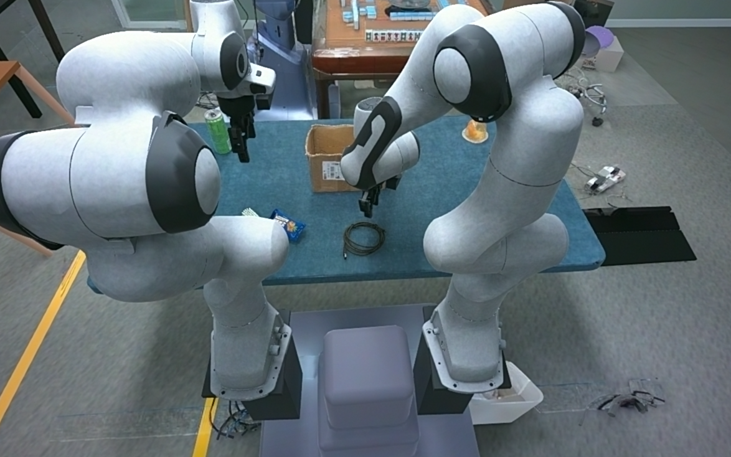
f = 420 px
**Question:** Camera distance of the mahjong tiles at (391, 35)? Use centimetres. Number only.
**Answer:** 198

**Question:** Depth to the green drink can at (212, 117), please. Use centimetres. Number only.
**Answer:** 133

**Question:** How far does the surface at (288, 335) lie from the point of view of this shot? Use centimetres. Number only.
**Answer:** 98

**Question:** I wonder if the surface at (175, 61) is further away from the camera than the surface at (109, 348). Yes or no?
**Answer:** No.

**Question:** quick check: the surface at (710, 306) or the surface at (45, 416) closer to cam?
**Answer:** surface at (45, 416)

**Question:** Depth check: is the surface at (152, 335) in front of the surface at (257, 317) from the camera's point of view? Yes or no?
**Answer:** No.

